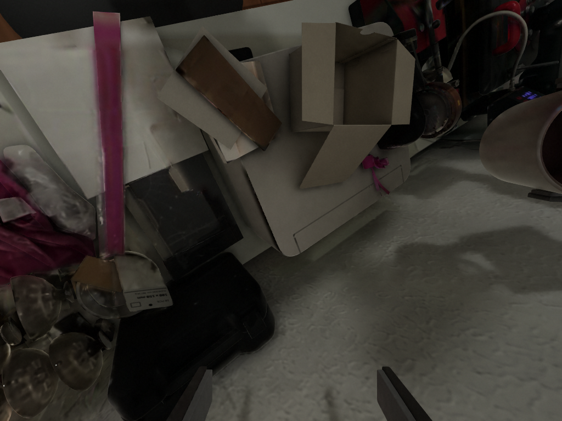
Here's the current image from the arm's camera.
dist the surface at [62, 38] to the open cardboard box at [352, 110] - 42.6 centimetres
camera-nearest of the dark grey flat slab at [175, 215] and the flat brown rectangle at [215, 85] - the flat brown rectangle
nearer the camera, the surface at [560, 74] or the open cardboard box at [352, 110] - the open cardboard box at [352, 110]
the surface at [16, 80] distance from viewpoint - 30.2 centimetres
